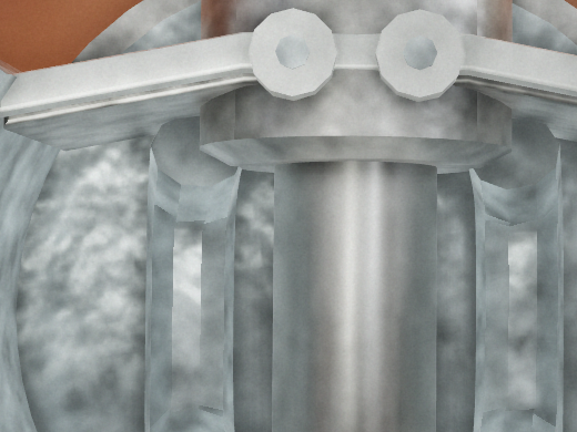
Guess how far the silver metal piston at (356, 349) is from the lens.
(1) 33 millimetres (2) 70 millimetres
2
does the camera sit more than 100 millimetres from pixel (270, 356)
(1) Yes (2) No
2
What's the z-distance of pixel (334, 85) from the camera?
(1) 98 millimetres (2) 66 millimetres
2
